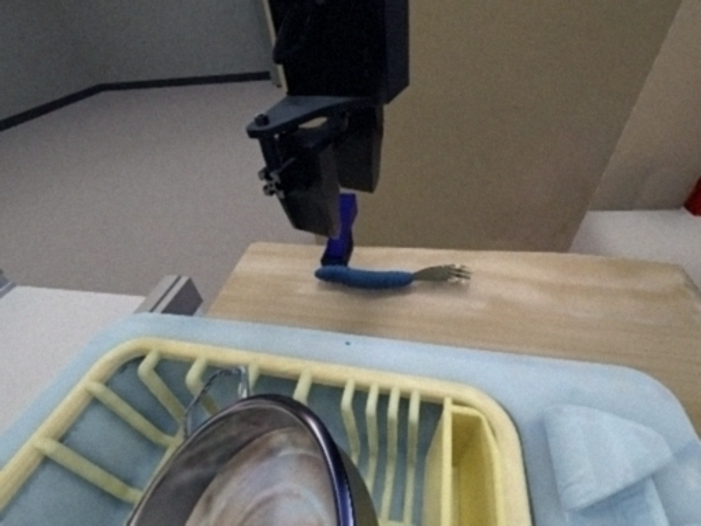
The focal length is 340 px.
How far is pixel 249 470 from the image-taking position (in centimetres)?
14.2

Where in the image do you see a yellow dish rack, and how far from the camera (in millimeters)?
(468,430), 130 millimeters

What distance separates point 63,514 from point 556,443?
0.197 meters

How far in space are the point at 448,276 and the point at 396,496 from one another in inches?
7.07

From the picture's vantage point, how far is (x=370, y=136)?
0.182 m

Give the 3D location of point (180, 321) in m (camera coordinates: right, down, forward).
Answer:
(-0.092, 0.031, 0.183)

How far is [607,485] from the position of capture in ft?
0.311

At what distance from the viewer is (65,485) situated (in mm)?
142

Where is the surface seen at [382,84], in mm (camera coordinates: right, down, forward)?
(12, -67, 127)

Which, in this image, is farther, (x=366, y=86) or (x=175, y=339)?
(x=175, y=339)

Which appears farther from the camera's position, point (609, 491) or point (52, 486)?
point (52, 486)

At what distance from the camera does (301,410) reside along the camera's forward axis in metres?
0.110

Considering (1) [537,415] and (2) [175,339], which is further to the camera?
(2) [175,339]

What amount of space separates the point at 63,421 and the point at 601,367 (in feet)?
0.734

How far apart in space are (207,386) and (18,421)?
0.082 meters

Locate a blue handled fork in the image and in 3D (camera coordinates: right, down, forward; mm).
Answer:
[329,274], at (-19, 10, 297)

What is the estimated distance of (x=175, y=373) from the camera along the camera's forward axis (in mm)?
182

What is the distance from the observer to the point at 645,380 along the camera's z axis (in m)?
0.133

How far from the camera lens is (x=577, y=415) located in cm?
11.1
